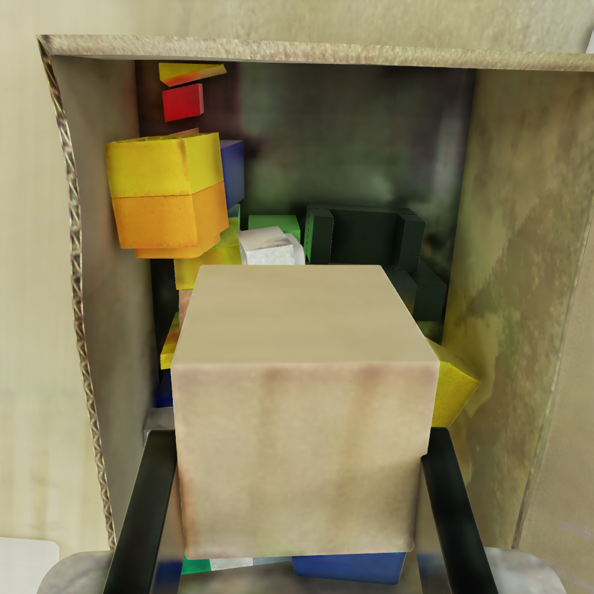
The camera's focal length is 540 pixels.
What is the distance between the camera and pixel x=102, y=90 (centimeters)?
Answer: The depth is 18.4 cm.
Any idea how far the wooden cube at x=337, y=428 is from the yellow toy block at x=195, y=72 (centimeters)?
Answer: It's about 17.4 cm.
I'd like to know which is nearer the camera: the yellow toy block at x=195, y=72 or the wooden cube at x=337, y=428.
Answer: The wooden cube is the nearer one.
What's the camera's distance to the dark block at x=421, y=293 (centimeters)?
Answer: 24.0 cm, roughly.
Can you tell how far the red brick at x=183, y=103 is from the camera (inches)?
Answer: I'd say 8.8 in.
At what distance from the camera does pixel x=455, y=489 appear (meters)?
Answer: Around 0.097 m.
